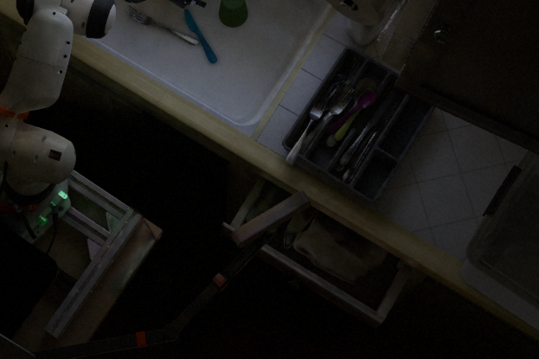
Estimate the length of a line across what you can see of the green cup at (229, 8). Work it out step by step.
Physical span ≈ 7.3 cm
Endpoints: (219, 8), (247, 8)
Span in pixels = 247 - 219 = 28 px
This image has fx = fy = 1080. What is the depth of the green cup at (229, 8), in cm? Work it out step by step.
Distance = focal length · physical span / span in pixels = 1080 · 7.3 / 28 = 281.6 cm
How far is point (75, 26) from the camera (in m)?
2.317
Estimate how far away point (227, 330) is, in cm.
332.2
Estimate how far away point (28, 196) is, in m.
2.452
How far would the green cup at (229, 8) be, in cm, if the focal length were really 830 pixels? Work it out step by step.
Distance = focal length · physical span / span in pixels = 830 · 7.3 / 28 = 216.4 cm
